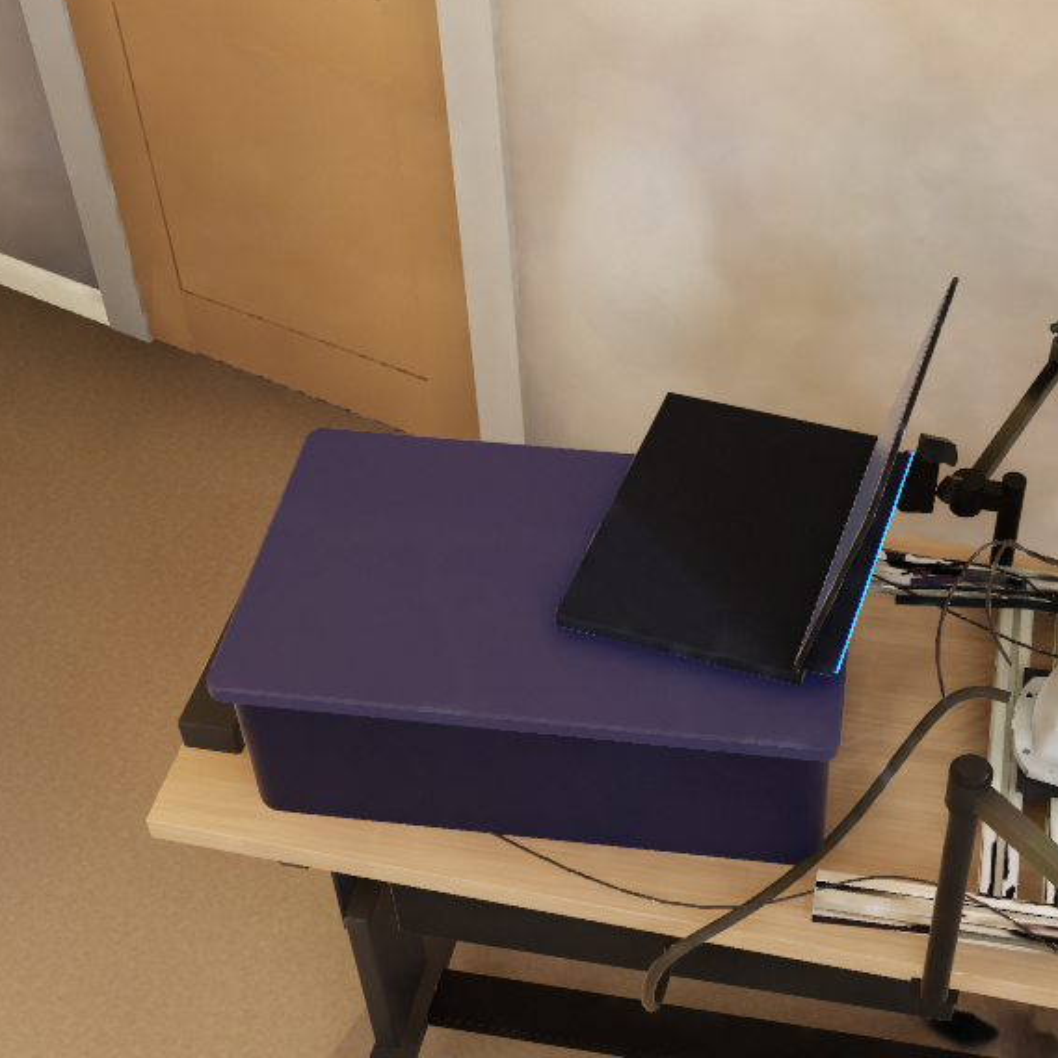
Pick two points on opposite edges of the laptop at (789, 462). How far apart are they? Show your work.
Real size ≈ 29.7 cm
Edge pixels: (656, 416), (898, 500)
Size in the image = √((898 − 656)² + (500 − 416)²) = 256 px
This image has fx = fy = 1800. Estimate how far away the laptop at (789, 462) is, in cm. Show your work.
Depth = focal length × real size / size in the image = 1800 × 29.7 / 256 = 208.8 cm
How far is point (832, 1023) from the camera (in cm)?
270.2
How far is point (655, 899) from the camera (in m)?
1.87
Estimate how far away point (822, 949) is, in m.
1.84
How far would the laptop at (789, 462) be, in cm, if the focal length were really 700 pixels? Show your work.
Depth = focal length × real size / size in the image = 700 × 29.7 / 256 = 81.2 cm
